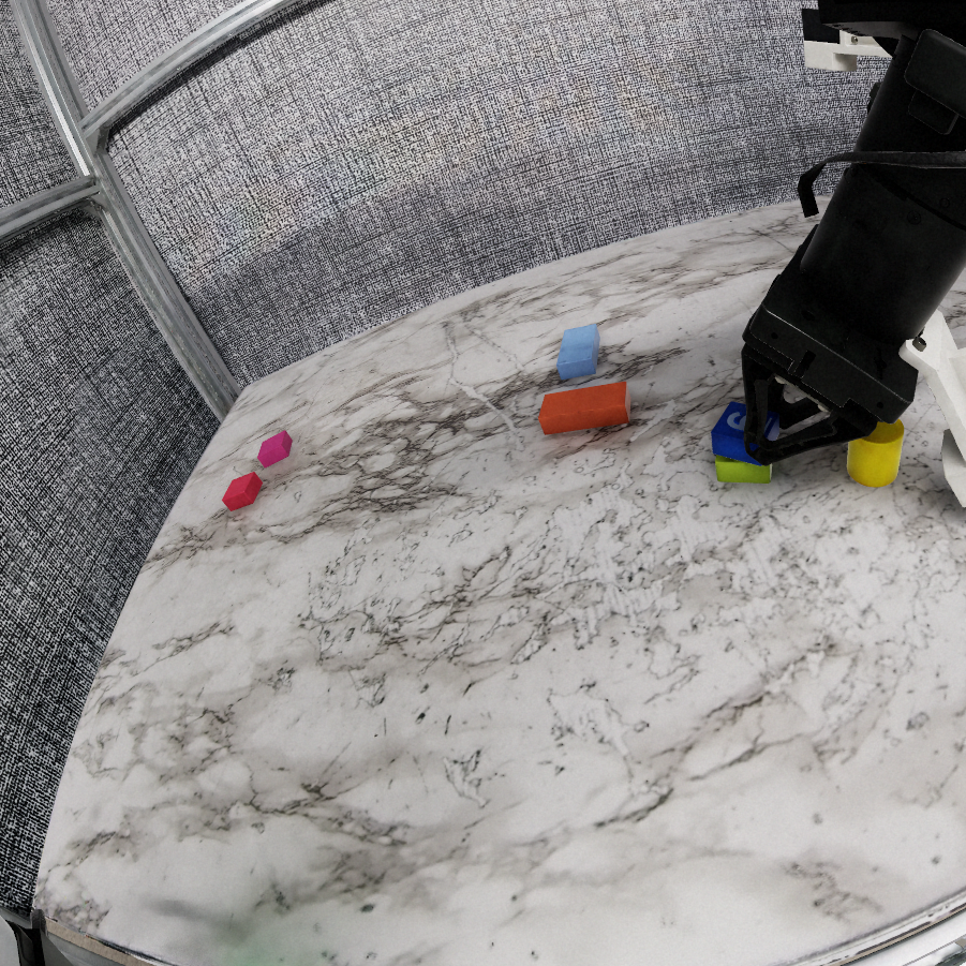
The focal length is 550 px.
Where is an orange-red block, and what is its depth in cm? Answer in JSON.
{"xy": [612, 412], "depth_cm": 35.3}
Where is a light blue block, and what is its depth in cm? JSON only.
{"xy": [583, 354], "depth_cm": 41.4}
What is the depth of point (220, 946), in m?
0.165
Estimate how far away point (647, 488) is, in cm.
30.9
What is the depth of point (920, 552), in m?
0.219
